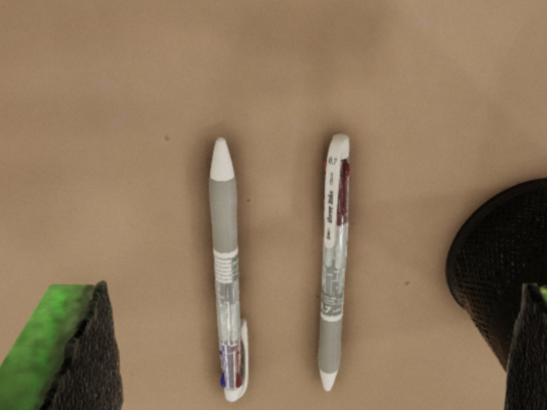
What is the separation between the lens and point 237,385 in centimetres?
32.1

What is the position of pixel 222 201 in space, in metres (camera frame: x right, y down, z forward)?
(-0.020, -0.001, 0.265)

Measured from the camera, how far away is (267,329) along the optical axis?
31.9cm

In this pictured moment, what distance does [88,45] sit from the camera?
23.7 cm

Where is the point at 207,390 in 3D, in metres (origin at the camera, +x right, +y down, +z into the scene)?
(-0.033, 0.095, 0.332)

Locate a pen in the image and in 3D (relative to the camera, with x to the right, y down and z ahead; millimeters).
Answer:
[229, 322], at (-20, 54, 298)

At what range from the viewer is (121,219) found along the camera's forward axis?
274 millimetres

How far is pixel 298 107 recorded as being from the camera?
0.263 metres

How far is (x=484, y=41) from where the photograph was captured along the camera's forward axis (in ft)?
0.862

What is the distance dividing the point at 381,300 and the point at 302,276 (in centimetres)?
4.5

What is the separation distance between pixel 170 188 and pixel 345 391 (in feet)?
0.514

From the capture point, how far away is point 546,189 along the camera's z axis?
295 millimetres

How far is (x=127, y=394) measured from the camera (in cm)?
32.4
